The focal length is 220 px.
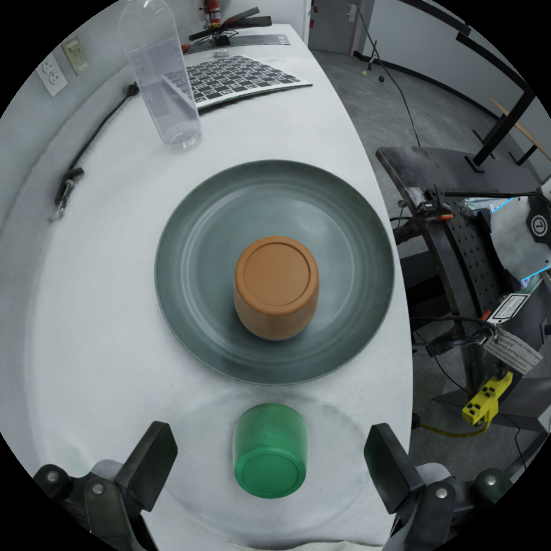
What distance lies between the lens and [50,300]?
22.1cm

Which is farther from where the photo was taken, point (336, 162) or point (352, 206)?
point (336, 162)

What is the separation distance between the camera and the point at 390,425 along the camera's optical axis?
0.597 feet

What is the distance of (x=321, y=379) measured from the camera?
7.96 inches

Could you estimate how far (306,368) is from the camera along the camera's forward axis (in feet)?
0.613

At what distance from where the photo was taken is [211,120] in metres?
0.331

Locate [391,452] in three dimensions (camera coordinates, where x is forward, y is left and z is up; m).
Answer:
(0.051, -0.041, -0.062)

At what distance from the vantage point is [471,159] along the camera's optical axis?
14.79 inches

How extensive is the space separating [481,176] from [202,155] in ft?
2.326

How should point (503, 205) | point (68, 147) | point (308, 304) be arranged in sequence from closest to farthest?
point (308, 304) < point (503, 205) < point (68, 147)

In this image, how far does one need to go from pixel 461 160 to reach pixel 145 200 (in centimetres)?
73.7

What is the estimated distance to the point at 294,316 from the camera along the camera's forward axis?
0.130 metres

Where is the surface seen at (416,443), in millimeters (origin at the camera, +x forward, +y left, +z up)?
(828, -838, -994)

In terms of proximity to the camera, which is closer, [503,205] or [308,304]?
[308,304]

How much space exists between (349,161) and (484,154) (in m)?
0.471

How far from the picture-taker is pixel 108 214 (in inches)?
10.46

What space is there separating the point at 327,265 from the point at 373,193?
0.141 m
